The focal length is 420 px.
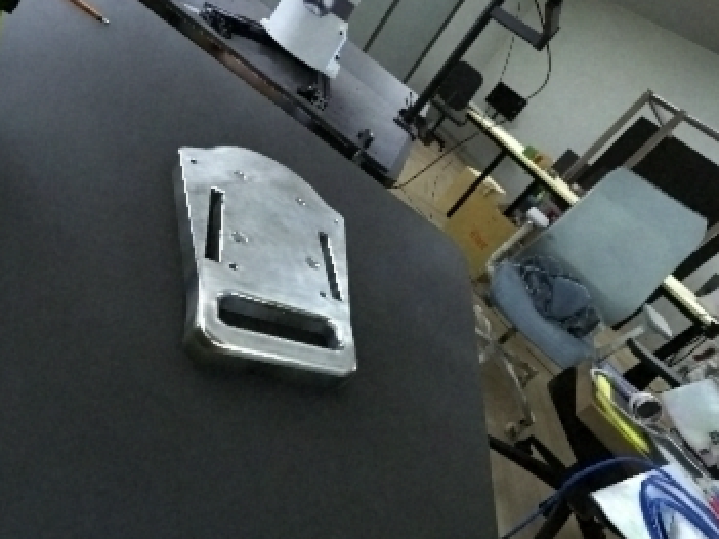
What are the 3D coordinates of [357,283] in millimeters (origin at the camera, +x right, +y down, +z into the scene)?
(-1, 12, 446)

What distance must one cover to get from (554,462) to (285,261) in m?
1.566

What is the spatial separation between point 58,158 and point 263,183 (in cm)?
17.3

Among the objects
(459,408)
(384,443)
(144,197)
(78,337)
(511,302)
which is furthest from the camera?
(511,302)

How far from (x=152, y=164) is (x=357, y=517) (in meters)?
0.328

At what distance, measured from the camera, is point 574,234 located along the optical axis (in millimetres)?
1826

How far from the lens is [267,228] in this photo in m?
0.381

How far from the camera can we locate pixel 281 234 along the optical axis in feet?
1.271

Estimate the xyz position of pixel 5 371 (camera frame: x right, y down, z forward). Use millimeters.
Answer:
(-166, 46, 207)

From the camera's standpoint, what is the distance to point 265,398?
28.2cm

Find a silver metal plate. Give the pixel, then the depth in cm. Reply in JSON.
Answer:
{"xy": [269, 205], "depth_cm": 41.0}

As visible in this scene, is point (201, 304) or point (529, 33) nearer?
point (201, 304)

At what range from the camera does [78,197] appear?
30.4 centimetres

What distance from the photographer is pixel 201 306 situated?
27.5 centimetres

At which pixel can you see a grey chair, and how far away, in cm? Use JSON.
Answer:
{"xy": [574, 240], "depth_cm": 183.6}

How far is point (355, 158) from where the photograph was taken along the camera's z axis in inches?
29.43

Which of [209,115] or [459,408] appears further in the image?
[209,115]

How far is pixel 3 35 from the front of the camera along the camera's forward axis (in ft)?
1.250

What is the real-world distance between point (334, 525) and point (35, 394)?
0.553 feet

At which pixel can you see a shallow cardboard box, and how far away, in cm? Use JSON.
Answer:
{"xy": [615, 417], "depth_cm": 117.5}

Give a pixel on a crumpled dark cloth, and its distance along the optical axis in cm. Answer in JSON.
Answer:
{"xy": [554, 287], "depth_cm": 161.1}
